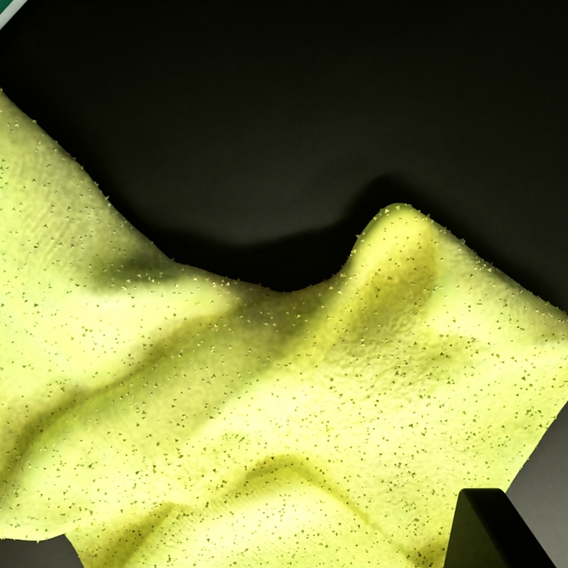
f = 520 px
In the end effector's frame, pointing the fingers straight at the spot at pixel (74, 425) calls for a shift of 5.1 cm left and 3.7 cm down.
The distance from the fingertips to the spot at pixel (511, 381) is 14.3 cm.
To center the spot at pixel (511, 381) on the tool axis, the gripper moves 11.0 cm right and 3.1 cm down.
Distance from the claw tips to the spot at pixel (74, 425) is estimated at 9.1 cm.
